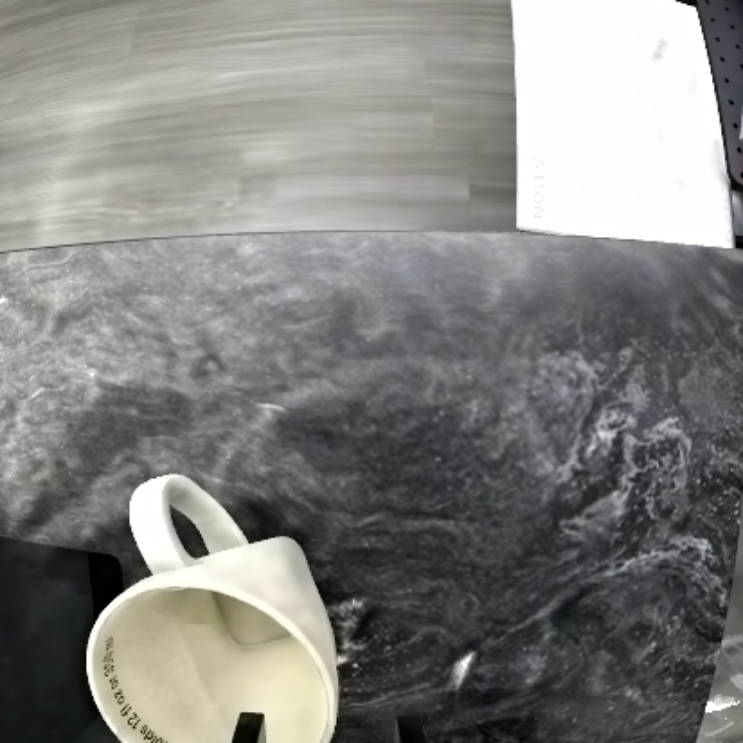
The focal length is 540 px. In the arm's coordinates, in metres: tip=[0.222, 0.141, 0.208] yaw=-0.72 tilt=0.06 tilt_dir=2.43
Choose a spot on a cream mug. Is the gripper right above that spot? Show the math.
Cream mug: pixel (211, 661)
Going straight down, the gripper lands at: (352, 589)
Error right in the picture: about -0.069 m
Error up in the picture: about -0.033 m
Picture right, in the arm's axes = (cos(yaw), sin(yaw)) = (cos(-0.72), sin(-0.72)) = (0.752, -0.659)
Picture up, in the arm's axes = (-sin(yaw), cos(yaw)) = (0.659, 0.752)
Move = error right * picture right + error up * picture up = -0.069 * (0.752, -0.659) + (-0.033) * (0.659, 0.752) = (-0.074, 0.021) m
Target = tip + move = (0.222, 0.141) + (-0.074, 0.021) = (0.148, 0.162) m
Distance to move = sqrt((-0.074)^2 + 0.021^2) = 0.077 m
Lined up (within 0.02 m)? 0.077 >= 0.02, so no
